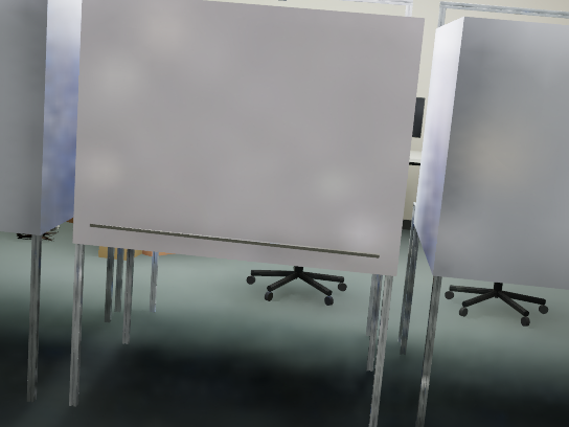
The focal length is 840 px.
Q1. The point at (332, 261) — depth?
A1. 317 cm

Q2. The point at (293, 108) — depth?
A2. 309 cm

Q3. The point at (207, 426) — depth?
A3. 330 cm

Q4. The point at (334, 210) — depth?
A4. 314 cm

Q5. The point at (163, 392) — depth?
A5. 358 cm

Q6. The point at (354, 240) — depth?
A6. 315 cm

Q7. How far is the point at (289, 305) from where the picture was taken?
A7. 501 cm

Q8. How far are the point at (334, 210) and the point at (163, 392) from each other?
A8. 113 cm

